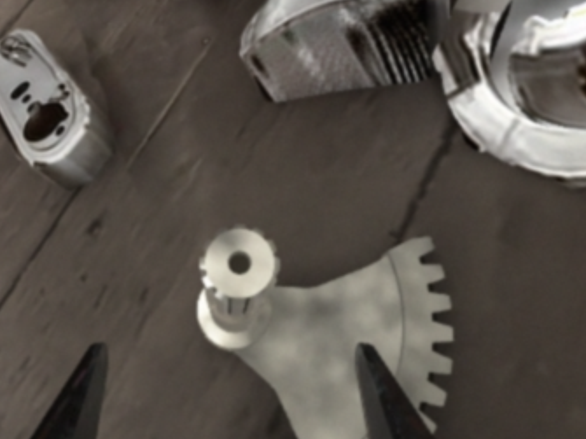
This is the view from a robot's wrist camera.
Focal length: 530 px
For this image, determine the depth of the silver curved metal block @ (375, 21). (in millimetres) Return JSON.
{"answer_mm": 219}

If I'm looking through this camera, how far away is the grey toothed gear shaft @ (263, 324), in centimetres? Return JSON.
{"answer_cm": 19.9}

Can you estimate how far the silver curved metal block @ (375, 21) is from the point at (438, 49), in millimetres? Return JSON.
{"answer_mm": 29}

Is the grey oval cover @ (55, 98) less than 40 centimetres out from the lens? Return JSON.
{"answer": true}

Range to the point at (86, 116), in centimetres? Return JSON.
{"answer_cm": 27.3}

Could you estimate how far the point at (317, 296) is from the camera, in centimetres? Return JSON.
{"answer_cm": 20.6}

